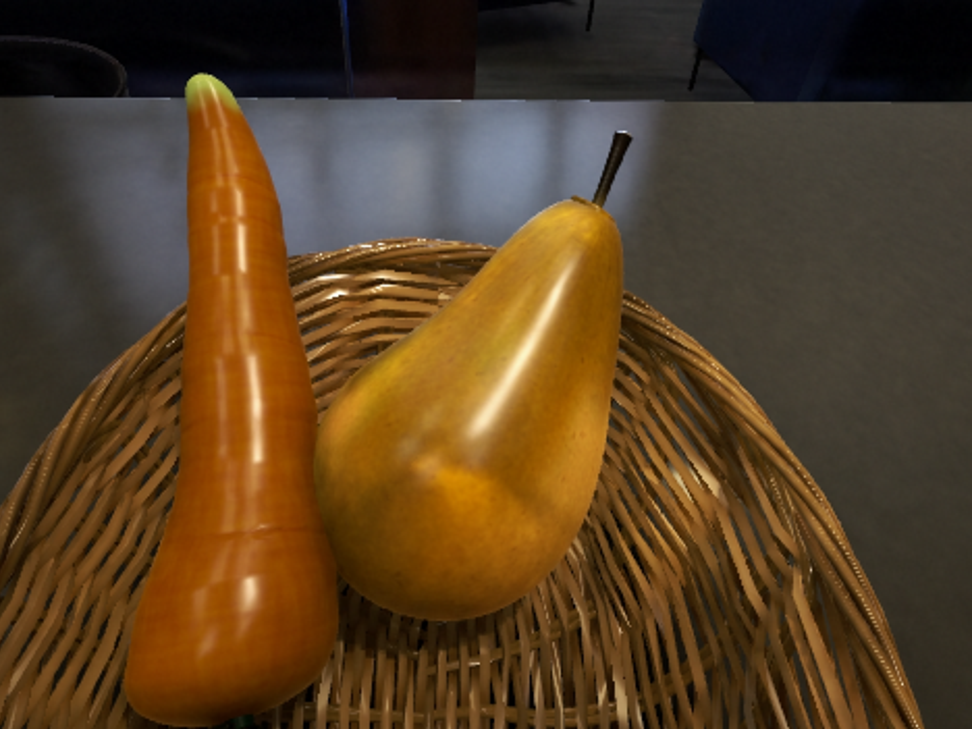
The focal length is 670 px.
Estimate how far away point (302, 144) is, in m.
0.34
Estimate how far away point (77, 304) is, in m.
0.25
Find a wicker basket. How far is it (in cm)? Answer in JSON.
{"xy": [800, 511], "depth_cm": 13.1}
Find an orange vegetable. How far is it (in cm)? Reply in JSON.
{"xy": [262, 547], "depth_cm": 12.5}
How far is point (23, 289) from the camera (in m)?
0.25
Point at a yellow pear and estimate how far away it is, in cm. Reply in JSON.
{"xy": [468, 441], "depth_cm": 13.1}
